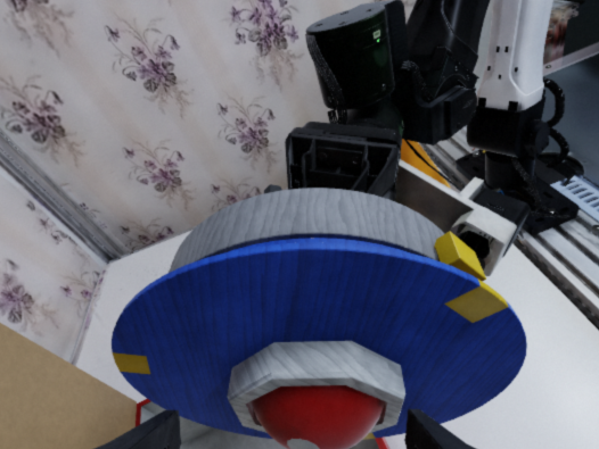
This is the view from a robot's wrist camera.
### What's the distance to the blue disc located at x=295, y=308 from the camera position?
4.8 in.

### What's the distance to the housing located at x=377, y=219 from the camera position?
5.1 in.

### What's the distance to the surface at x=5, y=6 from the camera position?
22.4 in.

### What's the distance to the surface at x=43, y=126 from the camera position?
26.6 in.

